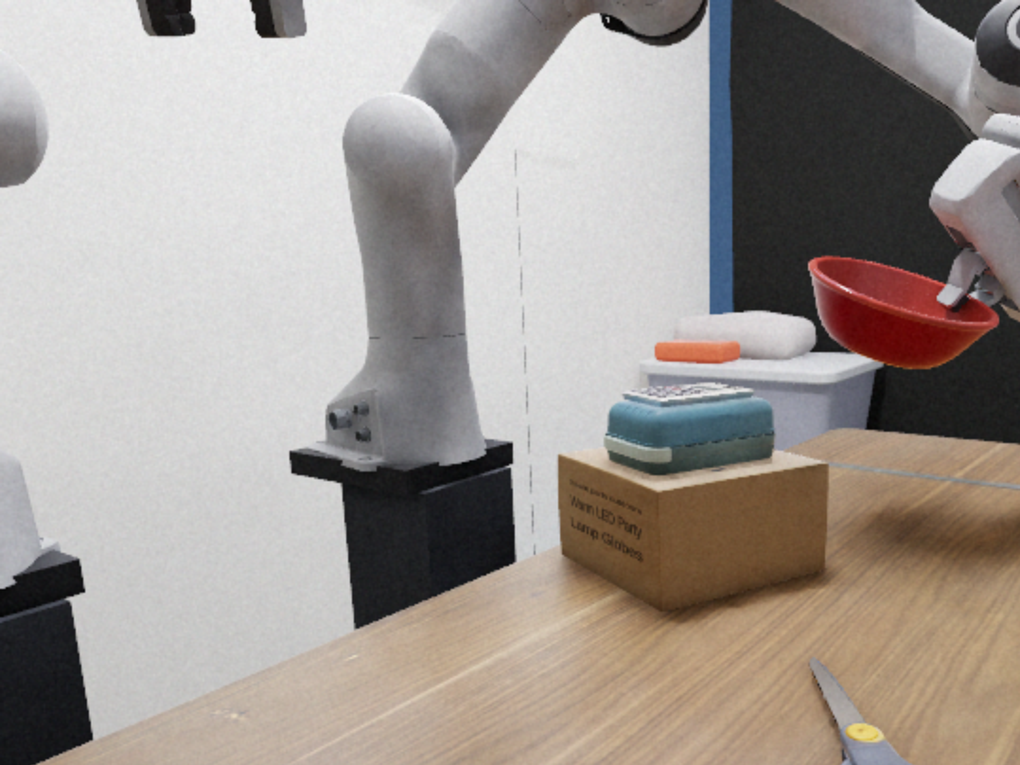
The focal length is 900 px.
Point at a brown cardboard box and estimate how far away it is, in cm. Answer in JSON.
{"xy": [735, 517], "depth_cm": 63.8}
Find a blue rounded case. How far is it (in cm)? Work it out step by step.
Pixel: (714, 438)
Edge pixels: (603, 440), (775, 432)
Size in the image = √((775 - 603)² + (440 - 432)²) = 172 px
Real size ≈ 13.1 cm
Distance = focal length · real size / size in the image = 900 · 13.1 / 172 = 68.5 cm
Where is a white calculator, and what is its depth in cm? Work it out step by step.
Pixel: (714, 394)
Edge pixels: (628, 399), (749, 390)
Size in the image = √((749 - 628)² + (399 - 390)²) = 121 px
Real size ≈ 9.2 cm
Distance = focal length · real size / size in the image = 900 · 9.2 / 121 = 68.4 cm
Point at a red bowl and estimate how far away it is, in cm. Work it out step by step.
Pixel: (865, 313)
Edge pixels: (813, 290), (972, 343)
Size in the image = √((972 - 813)² + (343 - 290)²) = 168 px
Real size ≈ 13.3 cm
Distance = focal length · real size / size in the image = 900 · 13.3 / 168 = 71.2 cm
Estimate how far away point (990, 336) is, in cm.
219.4
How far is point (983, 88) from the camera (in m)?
0.798
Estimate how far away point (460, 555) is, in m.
1.020
